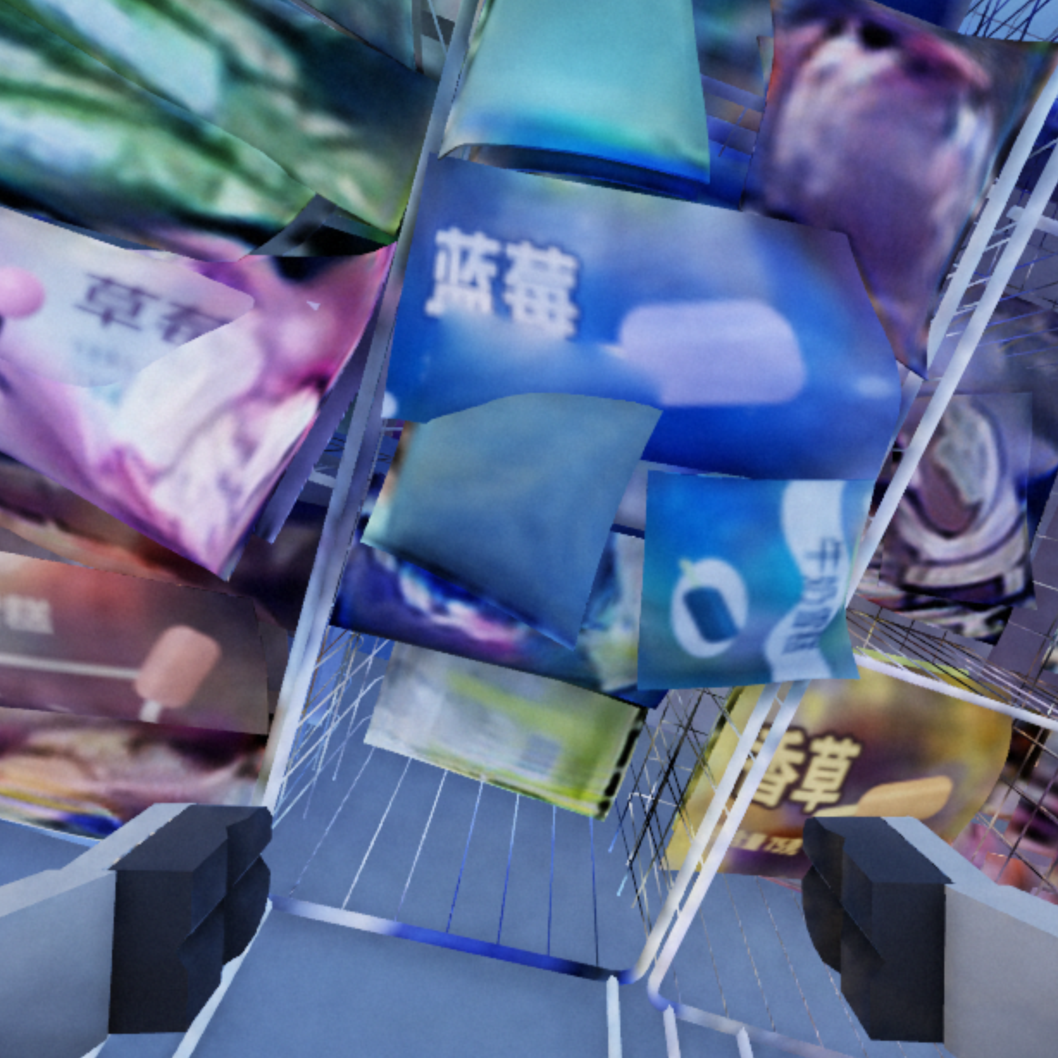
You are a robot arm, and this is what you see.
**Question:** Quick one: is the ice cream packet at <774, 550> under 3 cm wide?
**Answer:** No.

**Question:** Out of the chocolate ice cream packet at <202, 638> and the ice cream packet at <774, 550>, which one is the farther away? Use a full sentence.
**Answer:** Of the chocolate ice cream packet at <202, 638> and the ice cream packet at <774, 550>, the one farther from the camera is the chocolate ice cream packet.

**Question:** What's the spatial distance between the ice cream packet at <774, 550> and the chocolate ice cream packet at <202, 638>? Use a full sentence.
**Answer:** Taking depth into account, the ice cream packet at <774, 550> and the chocolate ice cream packet at <202, 638> are 22.2 cm apart.

